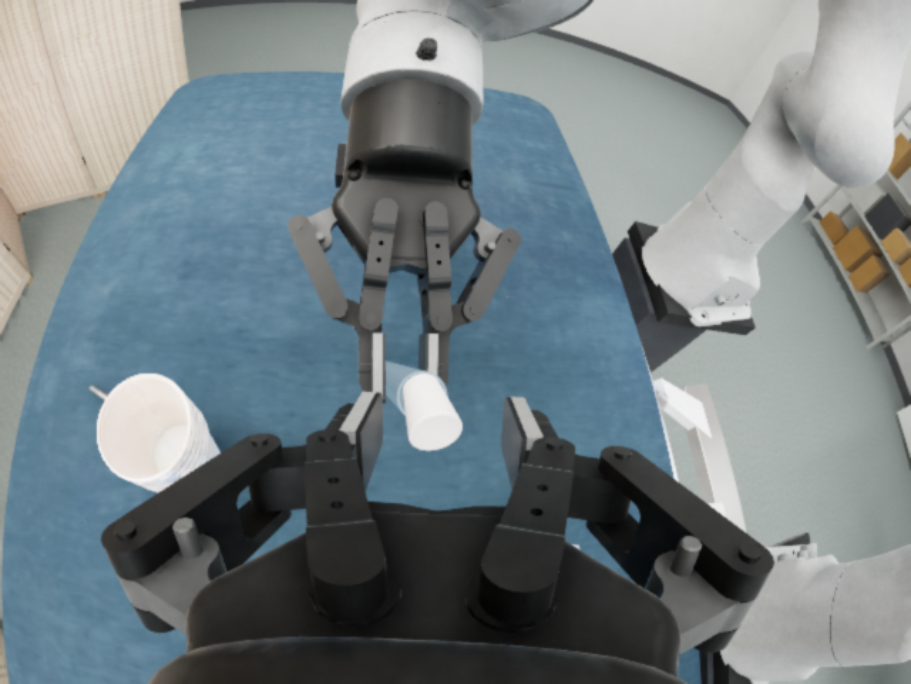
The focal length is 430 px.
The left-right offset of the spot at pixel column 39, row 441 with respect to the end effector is 16.6 inches to the left.
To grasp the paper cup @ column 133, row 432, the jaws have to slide left.
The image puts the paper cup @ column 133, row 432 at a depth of 9.8 inches.
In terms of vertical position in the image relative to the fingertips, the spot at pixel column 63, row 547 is further down.
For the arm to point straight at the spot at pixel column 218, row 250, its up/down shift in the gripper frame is 2.6 inches up.
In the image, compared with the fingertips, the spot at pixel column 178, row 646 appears lower.
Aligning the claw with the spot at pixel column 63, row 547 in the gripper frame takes 14.3 inches to the left and 7.1 inches down.
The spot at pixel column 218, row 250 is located 16.3 inches from the end effector's fingertips.
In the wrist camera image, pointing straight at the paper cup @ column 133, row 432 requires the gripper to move down.
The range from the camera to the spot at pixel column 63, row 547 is 9.6 inches.
